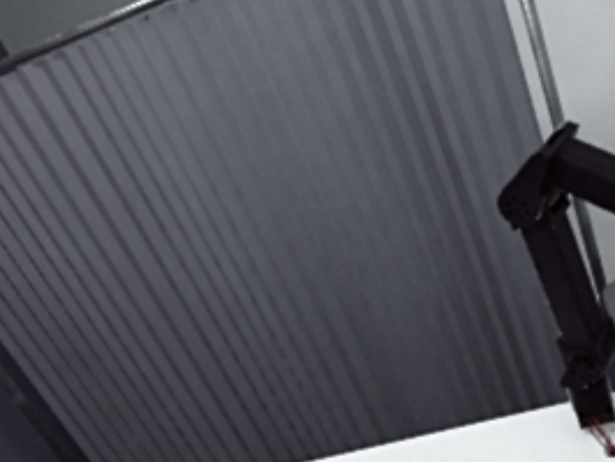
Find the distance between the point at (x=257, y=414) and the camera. 203 cm.
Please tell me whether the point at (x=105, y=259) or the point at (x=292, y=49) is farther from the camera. The point at (x=105, y=259).
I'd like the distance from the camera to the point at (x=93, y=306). 194 cm.
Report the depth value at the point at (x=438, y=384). 190 cm.
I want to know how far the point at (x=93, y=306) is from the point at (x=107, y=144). 46 cm.
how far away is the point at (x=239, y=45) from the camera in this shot 157 cm.
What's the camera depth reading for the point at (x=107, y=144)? 172 cm.
